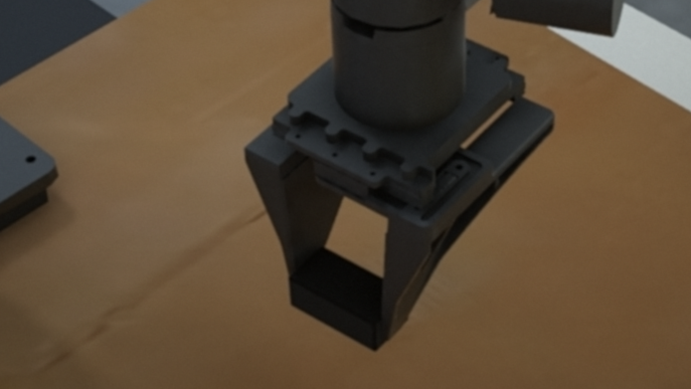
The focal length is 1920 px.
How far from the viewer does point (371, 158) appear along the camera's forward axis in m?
0.806

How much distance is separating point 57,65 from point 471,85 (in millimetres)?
368

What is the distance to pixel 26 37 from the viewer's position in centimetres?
130.3

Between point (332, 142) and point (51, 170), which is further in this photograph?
point (51, 170)

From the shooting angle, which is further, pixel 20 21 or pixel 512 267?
pixel 20 21

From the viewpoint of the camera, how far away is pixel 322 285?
0.868 metres

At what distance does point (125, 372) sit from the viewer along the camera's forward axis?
3.113 ft

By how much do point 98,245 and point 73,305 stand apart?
4.5 cm

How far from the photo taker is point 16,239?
1018 mm

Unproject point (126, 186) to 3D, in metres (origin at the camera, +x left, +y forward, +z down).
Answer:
(0.120, 1.047, -0.004)

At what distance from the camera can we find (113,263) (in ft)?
3.294

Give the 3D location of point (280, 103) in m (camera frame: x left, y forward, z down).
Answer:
(0.037, 1.094, -0.052)

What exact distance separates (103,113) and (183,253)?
12.4cm

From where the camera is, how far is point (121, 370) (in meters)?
0.950

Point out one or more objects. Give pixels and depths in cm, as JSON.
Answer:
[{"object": "black block", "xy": [328, 287], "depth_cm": 86.7}]

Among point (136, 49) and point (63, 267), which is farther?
point (136, 49)

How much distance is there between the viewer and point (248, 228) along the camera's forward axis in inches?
40.21

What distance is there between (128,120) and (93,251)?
105 millimetres
